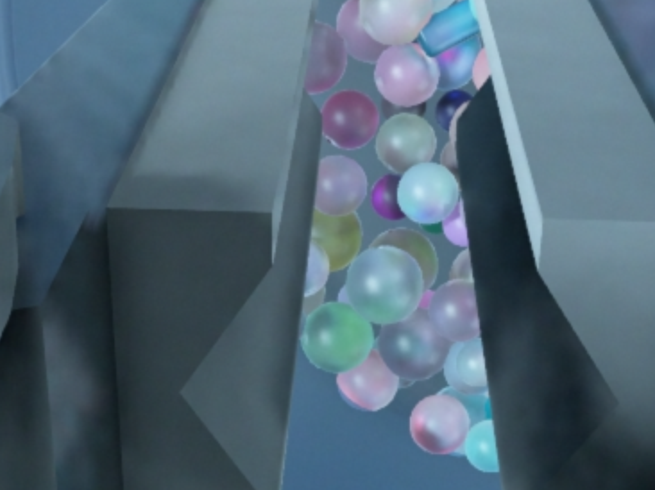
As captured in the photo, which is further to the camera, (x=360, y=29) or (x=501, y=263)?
(x=360, y=29)

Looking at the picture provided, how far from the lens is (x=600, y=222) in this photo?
6.1cm

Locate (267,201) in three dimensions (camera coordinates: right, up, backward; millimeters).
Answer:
(-3, 2, -62)

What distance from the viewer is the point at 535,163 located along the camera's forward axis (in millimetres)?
67

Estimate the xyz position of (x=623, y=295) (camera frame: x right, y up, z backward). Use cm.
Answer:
(1.4, -0.2, -6.2)

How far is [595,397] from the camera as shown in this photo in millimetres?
67

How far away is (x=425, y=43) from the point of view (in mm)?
170

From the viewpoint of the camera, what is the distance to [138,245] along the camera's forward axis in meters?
0.062

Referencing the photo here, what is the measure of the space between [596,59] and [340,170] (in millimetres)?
91

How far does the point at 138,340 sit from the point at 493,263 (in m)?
0.035

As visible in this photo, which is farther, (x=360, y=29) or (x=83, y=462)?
(x=360, y=29)

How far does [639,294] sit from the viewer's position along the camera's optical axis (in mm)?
62

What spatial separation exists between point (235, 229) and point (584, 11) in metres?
0.042

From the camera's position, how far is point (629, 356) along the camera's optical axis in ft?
0.208

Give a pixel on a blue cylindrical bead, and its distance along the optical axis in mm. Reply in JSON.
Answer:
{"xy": [460, 15], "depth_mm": 172}

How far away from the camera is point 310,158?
0.111 metres
